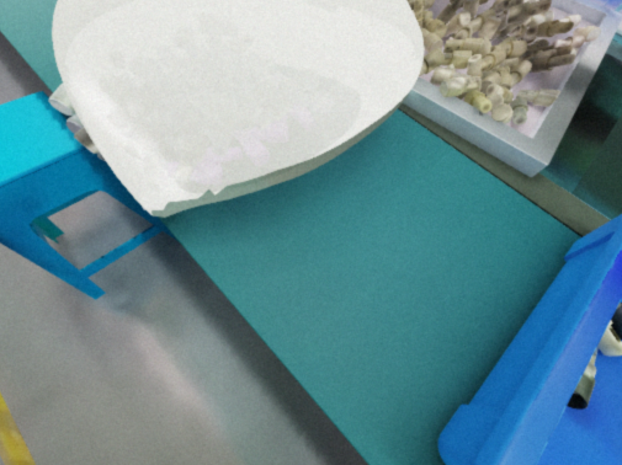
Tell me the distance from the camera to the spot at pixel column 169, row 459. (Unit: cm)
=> 67.3
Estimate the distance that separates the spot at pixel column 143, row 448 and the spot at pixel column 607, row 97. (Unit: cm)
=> 128.2
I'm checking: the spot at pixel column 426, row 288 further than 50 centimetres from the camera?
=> Nope
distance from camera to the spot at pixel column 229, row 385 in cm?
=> 77.0
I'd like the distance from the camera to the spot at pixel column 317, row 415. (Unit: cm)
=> 75.3
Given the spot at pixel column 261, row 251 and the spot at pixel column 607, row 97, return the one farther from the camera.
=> spot at pixel column 607, row 97
